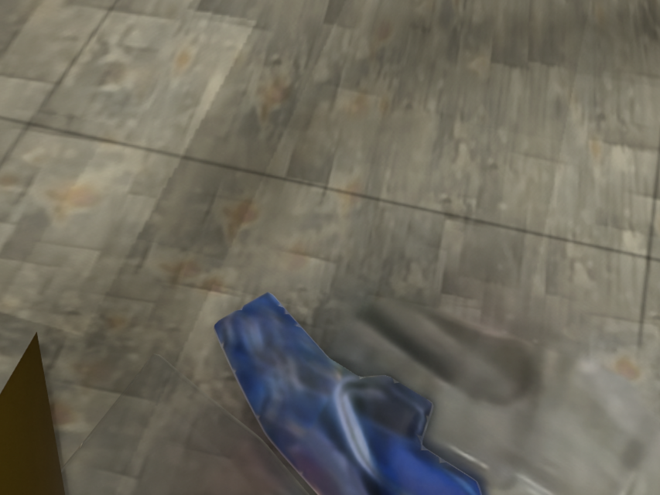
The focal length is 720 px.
Taking depth into account, the surface at (317, 352) and the blue bag at (363, 455) are 8.9cm apart.
Taking depth into account, the surface at (446, 469) and the surface at (432, 464) are 1.0cm apart.
Taking depth into account, the surface at (56, 482) and the surface at (420, 406) are 25.9cm apart.
Taking depth into account, the surface at (369, 394) and the surface at (399, 404) are 2.3cm apart.
The estimated depth of the surface at (420, 406) from the camera is 53.1cm.
The scene depth at the surface at (432, 464) is 50.8cm.
